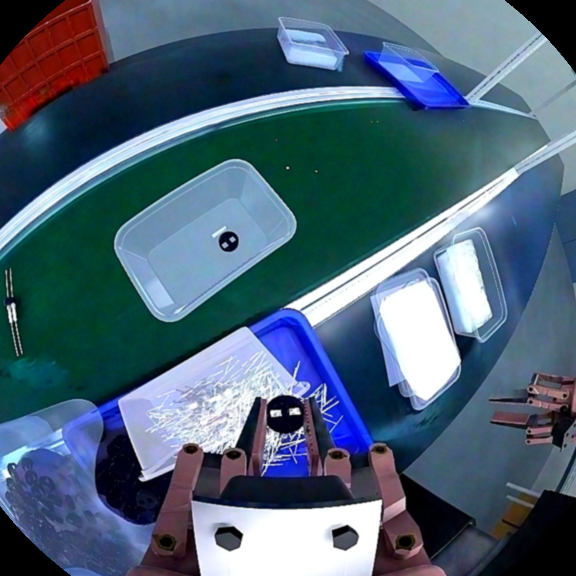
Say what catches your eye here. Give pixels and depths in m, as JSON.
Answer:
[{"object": "clear tub", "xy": [182, 259], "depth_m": 0.298}, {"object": "black end cap", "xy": [289, 423], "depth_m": 0.146}]

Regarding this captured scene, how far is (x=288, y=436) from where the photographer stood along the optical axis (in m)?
0.28

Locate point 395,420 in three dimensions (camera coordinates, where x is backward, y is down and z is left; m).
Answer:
(-0.329, 0.209, -0.170)

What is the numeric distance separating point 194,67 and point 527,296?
1032 mm

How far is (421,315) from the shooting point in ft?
1.11

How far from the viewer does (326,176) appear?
0.37 m

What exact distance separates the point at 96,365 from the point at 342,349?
0.34 metres

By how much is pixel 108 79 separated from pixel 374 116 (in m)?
0.60

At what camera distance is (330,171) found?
37.5cm

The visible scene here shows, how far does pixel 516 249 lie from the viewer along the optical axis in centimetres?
50.1

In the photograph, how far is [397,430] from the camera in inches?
12.87

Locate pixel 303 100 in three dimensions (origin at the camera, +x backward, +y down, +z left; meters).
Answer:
(-0.375, -0.353, -0.030)

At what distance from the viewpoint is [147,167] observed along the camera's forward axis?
30.4 cm

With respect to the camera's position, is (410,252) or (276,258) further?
(410,252)

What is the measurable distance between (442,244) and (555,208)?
4.391 feet

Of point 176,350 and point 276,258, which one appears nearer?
point 176,350

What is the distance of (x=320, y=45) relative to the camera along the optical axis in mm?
410
